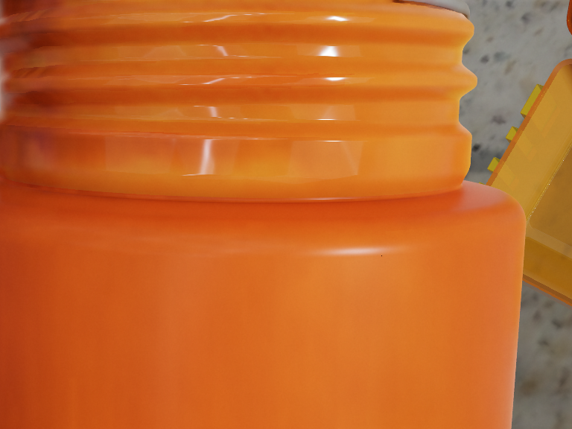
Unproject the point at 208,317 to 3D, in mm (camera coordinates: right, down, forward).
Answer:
(-5, 6, 51)

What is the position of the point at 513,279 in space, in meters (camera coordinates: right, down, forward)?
(0.017, 0.005, 0.064)

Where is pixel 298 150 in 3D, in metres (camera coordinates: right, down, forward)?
(0.001, -0.004, 0.055)

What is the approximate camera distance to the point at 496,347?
6.2cm

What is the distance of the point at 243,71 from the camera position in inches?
2.10

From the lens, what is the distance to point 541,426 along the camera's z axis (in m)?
0.15

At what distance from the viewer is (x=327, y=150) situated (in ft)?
0.18

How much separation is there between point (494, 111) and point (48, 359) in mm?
136

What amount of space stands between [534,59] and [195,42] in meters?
0.13

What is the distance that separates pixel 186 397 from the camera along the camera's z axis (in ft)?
0.17

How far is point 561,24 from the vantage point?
0.17 m

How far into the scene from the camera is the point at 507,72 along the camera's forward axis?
0.17 m

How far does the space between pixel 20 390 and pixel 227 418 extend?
0.01m

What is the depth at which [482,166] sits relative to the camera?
16.9 cm

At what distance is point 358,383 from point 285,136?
0.02 metres

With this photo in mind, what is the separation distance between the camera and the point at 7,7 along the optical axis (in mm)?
63

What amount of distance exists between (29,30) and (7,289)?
0.72 inches
